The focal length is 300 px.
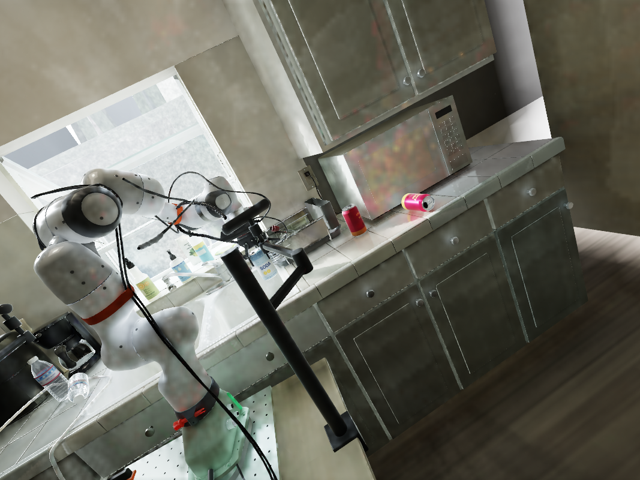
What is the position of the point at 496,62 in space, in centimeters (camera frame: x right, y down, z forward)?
(97.9, -99.1, 172.1)

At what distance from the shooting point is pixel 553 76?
69.39 inches

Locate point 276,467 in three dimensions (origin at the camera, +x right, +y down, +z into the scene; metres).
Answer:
(-0.103, 0.528, 0.685)

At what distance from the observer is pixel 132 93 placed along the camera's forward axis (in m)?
1.29

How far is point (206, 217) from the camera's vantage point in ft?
3.12

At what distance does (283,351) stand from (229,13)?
4.572 feet

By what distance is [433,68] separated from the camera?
115.0cm

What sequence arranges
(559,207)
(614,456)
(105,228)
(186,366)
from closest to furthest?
1. (105,228)
2. (186,366)
3. (614,456)
4. (559,207)

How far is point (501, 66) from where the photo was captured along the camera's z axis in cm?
173.7

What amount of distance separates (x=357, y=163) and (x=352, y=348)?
70.9 centimetres

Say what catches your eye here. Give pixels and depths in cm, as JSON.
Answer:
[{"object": "cupboard door", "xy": [328, 42], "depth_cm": 101.3}, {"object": "microwave oven", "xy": [375, 174], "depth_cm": 121.3}, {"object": "black appliance", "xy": [47, 335], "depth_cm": 116.8}]

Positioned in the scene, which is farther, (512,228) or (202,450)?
(512,228)

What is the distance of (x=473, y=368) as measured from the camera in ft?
4.31

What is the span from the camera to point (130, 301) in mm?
647

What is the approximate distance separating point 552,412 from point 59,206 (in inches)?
68.65

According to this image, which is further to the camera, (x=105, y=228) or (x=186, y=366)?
(x=186, y=366)

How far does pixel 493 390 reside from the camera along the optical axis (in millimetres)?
1394

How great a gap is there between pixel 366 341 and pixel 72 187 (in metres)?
0.99
